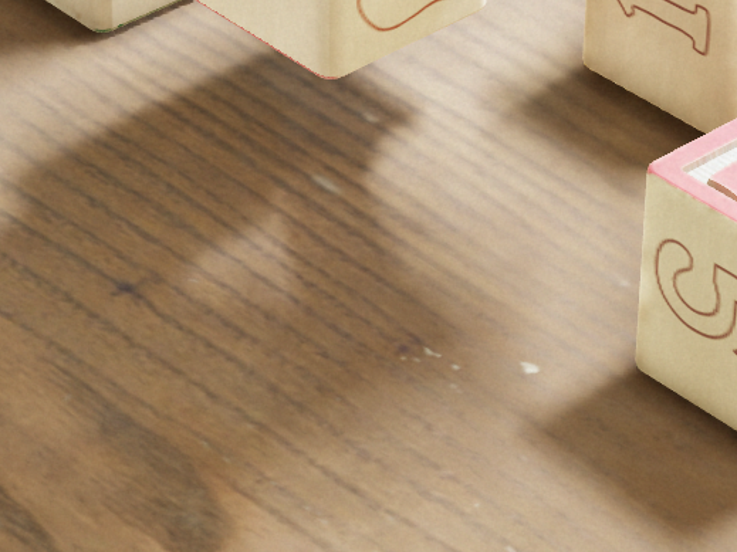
Prompt: i need the depth for the surface at (x=506, y=371)
Use inches. A rough figure will do.
Response: Close to 20 inches.

Prompt: Tell me which of the surface at (x=416, y=122) and the surface at (x=591, y=551) sits nearer to the lens.
Response: The surface at (x=591, y=551) is nearer the lens.

Prompt: What's the z-distance of the surface at (x=216, y=302) from the camera? Use inches. A rough figure will do.
Response: That's 21 inches.

Prompt: Let me know the depth of the surface at (x=271, y=490). Use inches. A rough figure will do.
Response: About 20 inches from the camera.

Prompt: Depth reading at the surface at (x=443, y=436)? Use inches. A rough figure will do.
Response: Somewhere near 20 inches.

Prompt: From the camera, how far is the surface at (x=280, y=447)? Use inches. A rough figure will do.
Response: Estimated at 20 inches.

